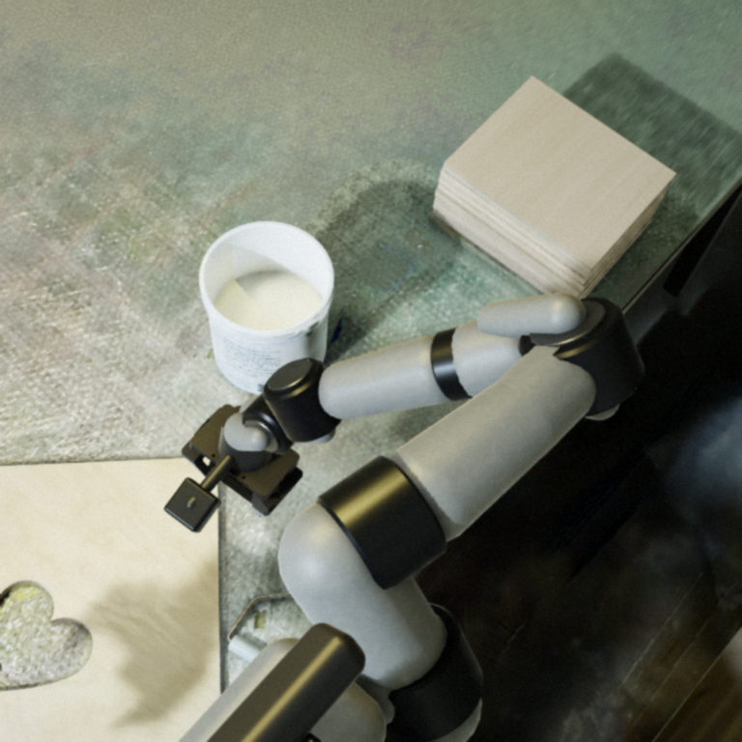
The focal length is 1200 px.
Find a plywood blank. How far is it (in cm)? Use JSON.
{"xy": [536, 187], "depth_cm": 157.8}
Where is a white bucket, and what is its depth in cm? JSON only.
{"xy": [283, 325], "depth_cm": 153.3}
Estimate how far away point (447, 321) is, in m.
1.634
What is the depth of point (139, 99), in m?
1.765
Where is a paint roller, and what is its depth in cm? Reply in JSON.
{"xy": [237, 646], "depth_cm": 140.4}
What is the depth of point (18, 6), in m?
1.828
